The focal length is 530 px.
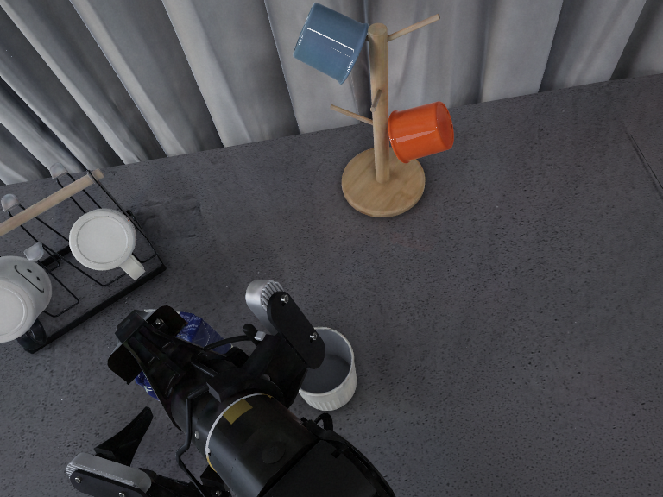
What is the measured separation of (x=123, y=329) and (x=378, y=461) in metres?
0.406

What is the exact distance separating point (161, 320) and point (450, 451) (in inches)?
16.73

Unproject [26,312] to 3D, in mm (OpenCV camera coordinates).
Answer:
(-375, 79, 646)

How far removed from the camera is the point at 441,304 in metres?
0.727

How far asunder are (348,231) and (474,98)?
1.224ft

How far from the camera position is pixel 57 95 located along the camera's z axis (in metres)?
0.824

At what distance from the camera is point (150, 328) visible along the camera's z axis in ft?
1.131

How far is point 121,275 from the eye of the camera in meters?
0.788

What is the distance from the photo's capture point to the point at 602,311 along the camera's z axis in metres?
0.697

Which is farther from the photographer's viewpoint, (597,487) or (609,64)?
(609,64)

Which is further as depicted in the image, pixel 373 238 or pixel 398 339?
pixel 373 238

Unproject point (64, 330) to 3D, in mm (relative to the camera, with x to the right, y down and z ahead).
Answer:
(-387, 119, 761)

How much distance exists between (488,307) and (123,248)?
0.486 m

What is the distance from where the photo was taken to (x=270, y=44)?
0.817 meters

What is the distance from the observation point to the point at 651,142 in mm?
818

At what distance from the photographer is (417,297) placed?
0.735 m

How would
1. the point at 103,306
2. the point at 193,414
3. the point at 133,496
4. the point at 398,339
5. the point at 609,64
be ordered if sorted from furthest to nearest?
the point at 609,64, the point at 103,306, the point at 398,339, the point at 133,496, the point at 193,414
